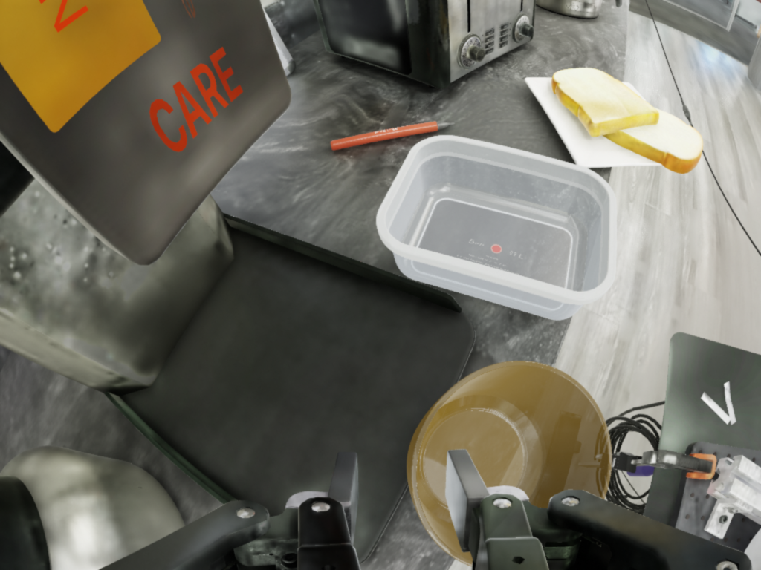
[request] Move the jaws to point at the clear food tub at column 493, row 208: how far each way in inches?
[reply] 4 in to the right; 6 in up.
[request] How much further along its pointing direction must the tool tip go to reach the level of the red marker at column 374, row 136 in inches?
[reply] About 10 in.
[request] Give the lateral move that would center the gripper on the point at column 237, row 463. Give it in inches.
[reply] 5 in to the left.
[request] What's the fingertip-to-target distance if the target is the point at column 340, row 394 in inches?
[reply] About 5 in.
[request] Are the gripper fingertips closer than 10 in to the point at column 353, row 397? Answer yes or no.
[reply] Yes.
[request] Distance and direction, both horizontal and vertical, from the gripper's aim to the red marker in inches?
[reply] 1 in to the left; 10 in up.
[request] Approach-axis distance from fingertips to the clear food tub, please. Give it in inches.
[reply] About 8 in.
